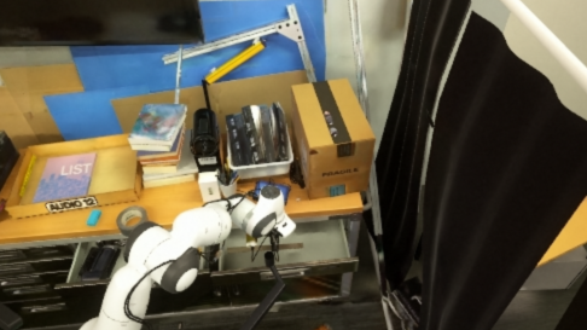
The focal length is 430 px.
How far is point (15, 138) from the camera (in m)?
2.36
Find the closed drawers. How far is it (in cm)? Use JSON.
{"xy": [63, 249], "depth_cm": 173.7}
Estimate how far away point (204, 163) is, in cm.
183.2
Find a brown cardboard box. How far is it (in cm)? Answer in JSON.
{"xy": [327, 116], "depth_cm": 167.7}
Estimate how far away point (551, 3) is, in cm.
215.5
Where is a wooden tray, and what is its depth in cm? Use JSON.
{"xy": [117, 157], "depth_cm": 195.8}
